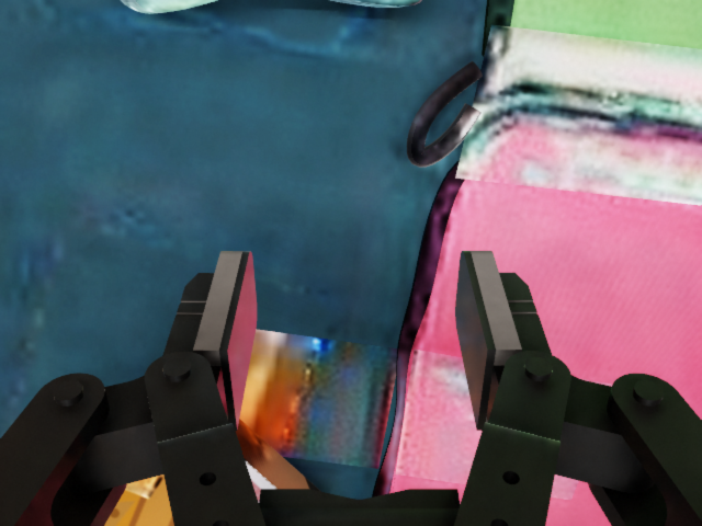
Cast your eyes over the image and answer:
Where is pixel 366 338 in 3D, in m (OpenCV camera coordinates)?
(0.006, 0.030, 0.311)

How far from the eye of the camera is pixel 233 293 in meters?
0.161

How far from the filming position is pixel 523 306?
164mm

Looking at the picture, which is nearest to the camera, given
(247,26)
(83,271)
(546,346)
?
(546,346)

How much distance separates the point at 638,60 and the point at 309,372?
0.174 meters

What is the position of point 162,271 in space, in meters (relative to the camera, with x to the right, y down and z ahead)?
(-0.075, 0.003, 0.305)

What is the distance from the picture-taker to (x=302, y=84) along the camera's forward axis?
11.37 inches

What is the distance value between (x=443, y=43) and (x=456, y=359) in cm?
12.3

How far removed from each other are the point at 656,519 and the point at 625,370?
0.182 meters

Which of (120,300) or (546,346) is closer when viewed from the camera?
(546,346)

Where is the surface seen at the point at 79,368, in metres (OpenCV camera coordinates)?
(-0.111, 0.043, 0.315)

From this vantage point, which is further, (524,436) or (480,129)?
(480,129)

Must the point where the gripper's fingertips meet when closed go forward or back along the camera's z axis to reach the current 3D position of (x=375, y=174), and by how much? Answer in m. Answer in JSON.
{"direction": "forward", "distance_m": 0.116}

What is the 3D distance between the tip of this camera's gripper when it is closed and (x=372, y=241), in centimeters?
12.3

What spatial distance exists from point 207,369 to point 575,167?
0.196 meters

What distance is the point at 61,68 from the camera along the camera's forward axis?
0.945 feet

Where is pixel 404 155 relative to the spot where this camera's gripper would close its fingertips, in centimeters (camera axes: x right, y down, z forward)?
(1.9, -4.8, 11.4)

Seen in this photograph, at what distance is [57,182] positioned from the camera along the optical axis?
0.977 ft

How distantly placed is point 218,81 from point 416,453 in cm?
16.9

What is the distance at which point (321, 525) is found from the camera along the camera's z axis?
0.375 ft

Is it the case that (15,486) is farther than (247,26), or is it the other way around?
(247,26)

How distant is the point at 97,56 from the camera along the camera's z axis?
11.30 inches

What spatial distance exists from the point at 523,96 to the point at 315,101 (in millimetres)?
78

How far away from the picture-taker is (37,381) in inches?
12.46

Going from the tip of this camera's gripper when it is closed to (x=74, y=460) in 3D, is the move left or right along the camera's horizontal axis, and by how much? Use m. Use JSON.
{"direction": "left", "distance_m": 0.047}

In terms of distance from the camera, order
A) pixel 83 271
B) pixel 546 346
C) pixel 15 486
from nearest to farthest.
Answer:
1. pixel 15 486
2. pixel 546 346
3. pixel 83 271

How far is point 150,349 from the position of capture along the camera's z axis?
313 millimetres
